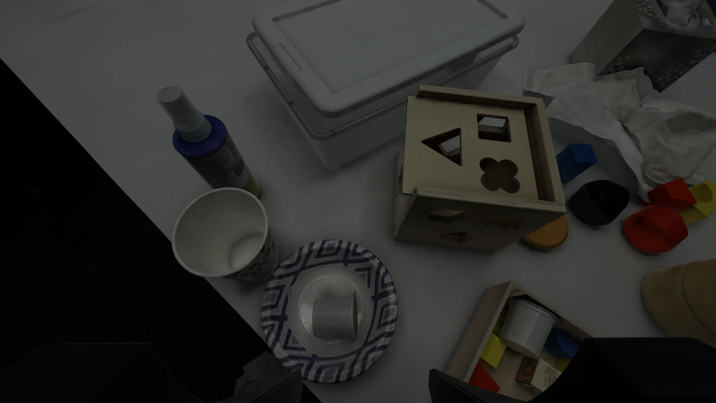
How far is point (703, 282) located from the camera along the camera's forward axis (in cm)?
31.1

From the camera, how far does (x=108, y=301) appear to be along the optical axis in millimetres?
986

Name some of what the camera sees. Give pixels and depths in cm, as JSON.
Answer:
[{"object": "paper cup", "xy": [235, 222], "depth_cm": 34.4}, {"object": "white tissue", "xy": [584, 102], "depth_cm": 45.5}, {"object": "wooden shape sorter cube", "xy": [473, 210], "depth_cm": 28.0}, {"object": "gray cylinder", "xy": [326, 313], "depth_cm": 30.9}]

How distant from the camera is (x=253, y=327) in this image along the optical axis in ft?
1.12

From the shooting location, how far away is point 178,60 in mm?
516

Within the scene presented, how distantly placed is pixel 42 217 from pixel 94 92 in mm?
1014

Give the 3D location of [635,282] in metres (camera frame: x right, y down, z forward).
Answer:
(0.367, 0.107, 0.382)

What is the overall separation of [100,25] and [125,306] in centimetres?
87.0

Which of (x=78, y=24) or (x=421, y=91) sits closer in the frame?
(x=421, y=91)

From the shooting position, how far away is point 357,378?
324 millimetres

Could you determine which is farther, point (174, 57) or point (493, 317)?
point (174, 57)

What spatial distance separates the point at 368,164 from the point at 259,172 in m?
0.16

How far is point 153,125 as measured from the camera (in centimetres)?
45.5

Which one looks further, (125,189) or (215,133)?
(125,189)

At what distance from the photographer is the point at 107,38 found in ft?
1.74

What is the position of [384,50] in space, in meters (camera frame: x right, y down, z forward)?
(0.033, -0.191, 0.366)

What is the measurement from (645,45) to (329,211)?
516mm

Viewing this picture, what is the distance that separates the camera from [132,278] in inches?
40.14
